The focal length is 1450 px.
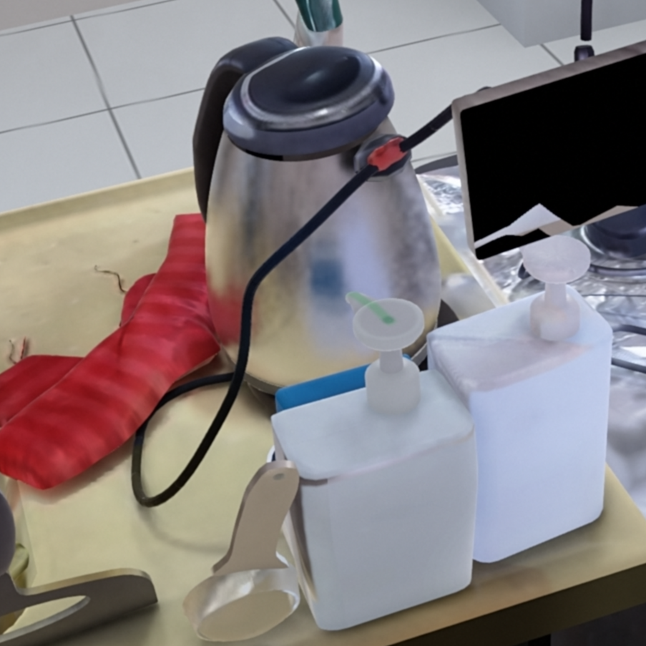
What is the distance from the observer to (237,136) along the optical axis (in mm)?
867

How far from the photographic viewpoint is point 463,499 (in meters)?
0.77

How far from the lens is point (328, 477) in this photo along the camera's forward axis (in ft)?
2.38

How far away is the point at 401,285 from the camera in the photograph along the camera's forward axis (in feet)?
2.96

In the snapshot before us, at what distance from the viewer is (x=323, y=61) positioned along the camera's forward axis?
0.87 metres

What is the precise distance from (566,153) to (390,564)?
0.27m

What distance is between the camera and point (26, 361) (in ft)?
3.28

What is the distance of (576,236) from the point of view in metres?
1.16

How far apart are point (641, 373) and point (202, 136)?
13.74 inches

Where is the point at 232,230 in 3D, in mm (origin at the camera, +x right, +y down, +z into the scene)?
(-55, -57, 887)

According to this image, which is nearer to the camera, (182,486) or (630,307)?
(182,486)

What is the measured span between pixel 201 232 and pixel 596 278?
0.30 m

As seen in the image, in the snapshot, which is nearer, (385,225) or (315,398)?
(315,398)

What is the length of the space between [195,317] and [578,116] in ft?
1.46

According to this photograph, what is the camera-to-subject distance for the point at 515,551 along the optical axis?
0.83 metres

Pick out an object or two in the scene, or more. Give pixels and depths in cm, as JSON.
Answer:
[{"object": "white soap dispenser", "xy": [558, 418], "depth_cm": 78.5}, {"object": "black kettle cord", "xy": [378, 159], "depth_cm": 74.5}, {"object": "cream utensil", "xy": [266, 593], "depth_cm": 76.9}, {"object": "red cloth", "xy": [155, 338], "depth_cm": 97.5}]

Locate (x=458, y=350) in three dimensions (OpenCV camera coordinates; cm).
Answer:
(7.2, 1.4, 77.0)

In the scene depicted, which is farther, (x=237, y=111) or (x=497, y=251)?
(x=237, y=111)
